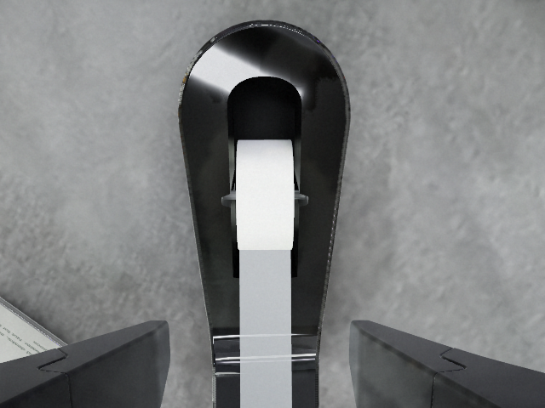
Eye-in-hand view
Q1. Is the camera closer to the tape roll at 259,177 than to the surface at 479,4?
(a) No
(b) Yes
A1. b

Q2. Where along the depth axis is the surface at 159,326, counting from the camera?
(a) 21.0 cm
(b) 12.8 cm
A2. b

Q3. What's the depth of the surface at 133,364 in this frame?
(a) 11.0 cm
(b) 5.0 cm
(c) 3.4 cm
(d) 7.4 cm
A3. a

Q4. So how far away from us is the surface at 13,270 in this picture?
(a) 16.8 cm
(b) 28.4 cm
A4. b

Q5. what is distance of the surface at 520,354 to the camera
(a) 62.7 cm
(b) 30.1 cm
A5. b

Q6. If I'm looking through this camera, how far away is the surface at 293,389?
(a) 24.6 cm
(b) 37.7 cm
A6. a

